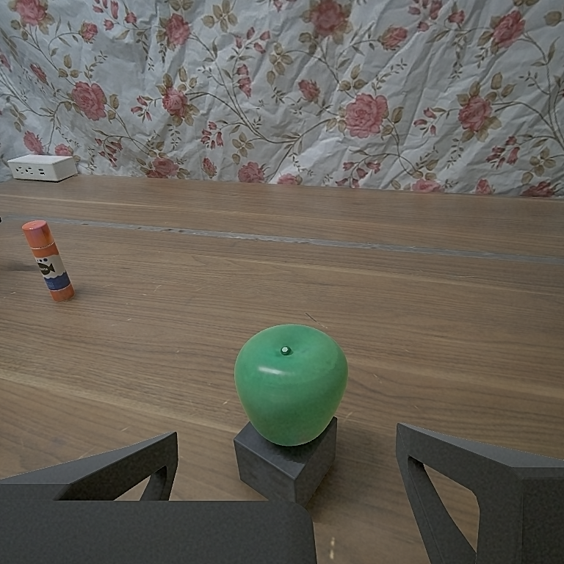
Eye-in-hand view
Q1. Determine the physical width of the green apple.
A1. Just about 0.069 metres.

Q2. Looking at this photo, what's the depth of the orange cylinder?
A2. I'd estimate 0.461 metres.

Q3. The white power socket box vs the green apple, which is nearer the lens?
A3. Looks like the green apple.

